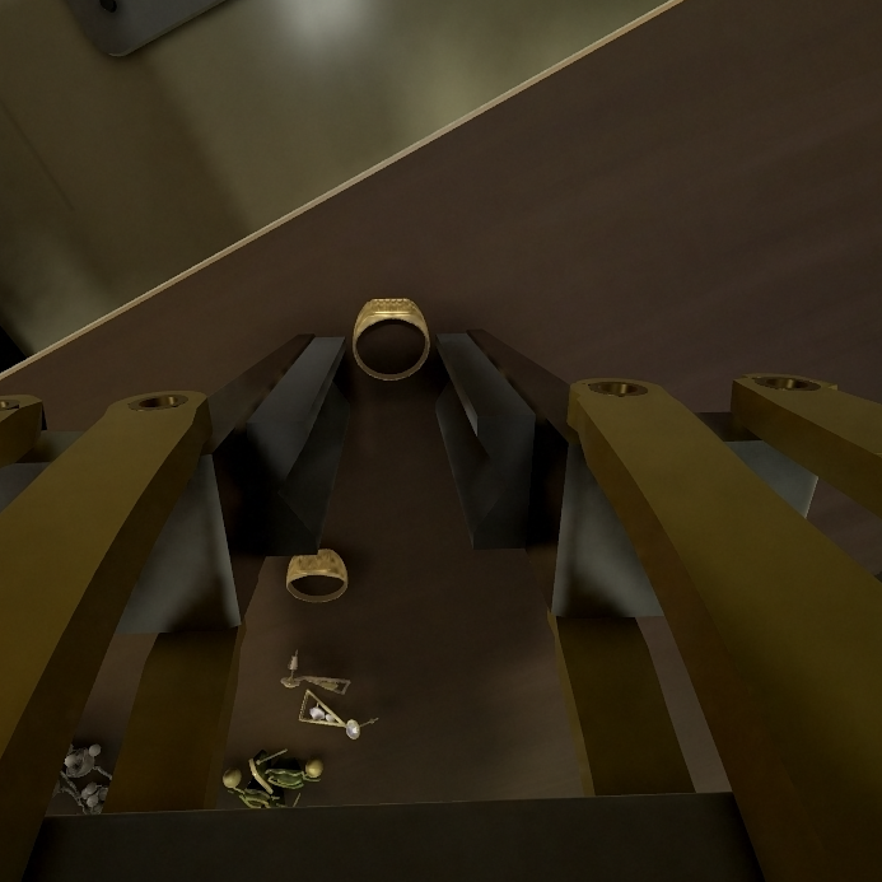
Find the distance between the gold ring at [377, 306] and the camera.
12.5 cm

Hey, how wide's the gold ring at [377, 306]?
1.9 cm

